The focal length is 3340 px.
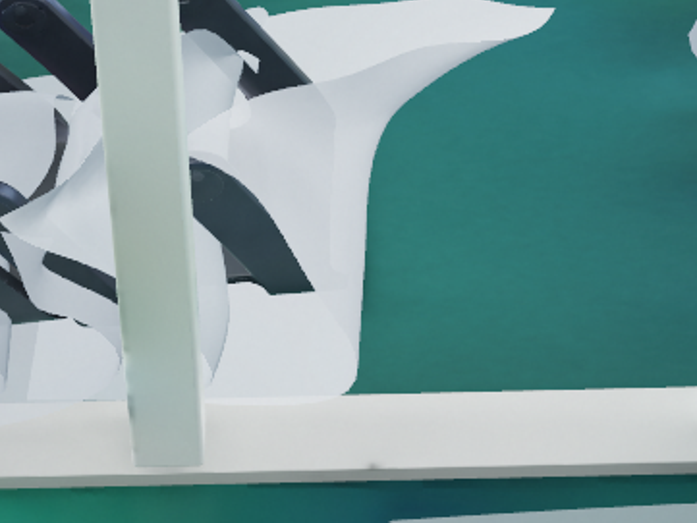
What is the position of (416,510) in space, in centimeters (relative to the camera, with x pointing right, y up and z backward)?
(3.8, -14.1, -189.1)

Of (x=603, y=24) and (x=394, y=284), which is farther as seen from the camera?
(x=603, y=24)

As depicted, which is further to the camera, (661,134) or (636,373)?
(661,134)

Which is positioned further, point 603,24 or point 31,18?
point 603,24

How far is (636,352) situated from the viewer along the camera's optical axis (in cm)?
195.7

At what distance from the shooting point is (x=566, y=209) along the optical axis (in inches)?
80.26

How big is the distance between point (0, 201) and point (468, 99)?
14.40 inches

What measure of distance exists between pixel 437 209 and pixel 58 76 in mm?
244

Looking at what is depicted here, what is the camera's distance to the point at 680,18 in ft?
7.073

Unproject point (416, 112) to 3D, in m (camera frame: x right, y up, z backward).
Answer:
(0.043, 0.094, -2.099)

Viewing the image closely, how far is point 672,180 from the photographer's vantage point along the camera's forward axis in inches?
80.89

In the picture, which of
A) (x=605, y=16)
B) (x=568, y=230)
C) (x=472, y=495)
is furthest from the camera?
(x=605, y=16)

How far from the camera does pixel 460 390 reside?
6.360 feet

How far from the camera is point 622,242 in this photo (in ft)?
6.624

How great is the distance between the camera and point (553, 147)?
207.6cm

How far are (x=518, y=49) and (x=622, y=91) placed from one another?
0.076 metres

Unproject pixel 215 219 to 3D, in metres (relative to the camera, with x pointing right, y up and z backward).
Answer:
(-0.077, 0.024, -1.918)

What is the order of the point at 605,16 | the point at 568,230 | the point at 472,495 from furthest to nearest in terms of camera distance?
the point at 605,16, the point at 568,230, the point at 472,495

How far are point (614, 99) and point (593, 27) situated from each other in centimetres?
6.7

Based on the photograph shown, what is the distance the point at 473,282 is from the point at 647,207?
0.124m

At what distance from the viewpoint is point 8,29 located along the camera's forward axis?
6.548 ft

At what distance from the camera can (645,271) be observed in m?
2.002

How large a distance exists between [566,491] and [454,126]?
0.963 feet
